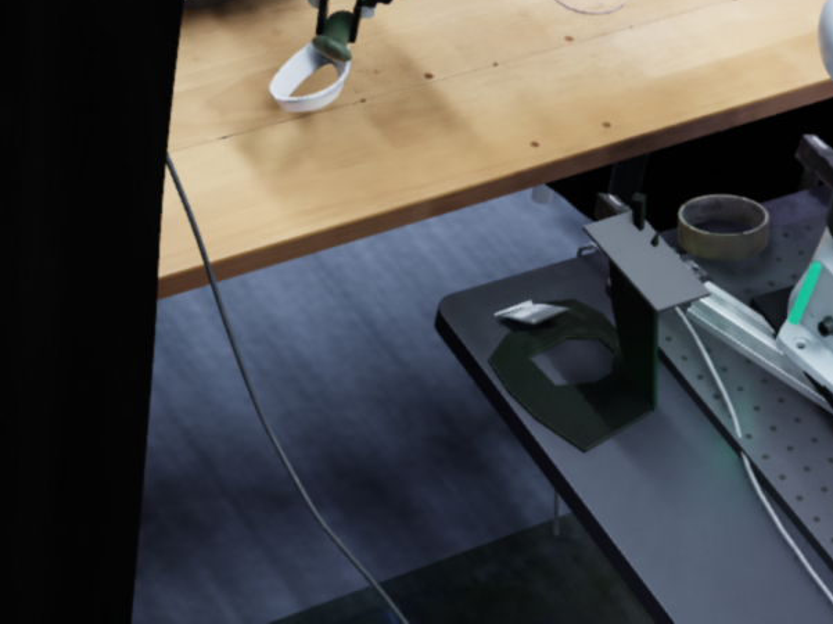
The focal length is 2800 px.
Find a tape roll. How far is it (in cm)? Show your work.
Pixel: (718, 250)
Edge pixels: (678, 227), (767, 227)
Size in the image = 767 - 678 = 89 px
Real size: about 8.0 cm
Distance from the camera = focal length * real size / size in the image = 2800 * 8.0 / 89 = 251.7 cm
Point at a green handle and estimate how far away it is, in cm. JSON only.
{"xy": [315, 54], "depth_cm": 251.9}
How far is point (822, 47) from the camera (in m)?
2.170
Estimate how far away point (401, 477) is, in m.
3.438
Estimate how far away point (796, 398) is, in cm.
238.6
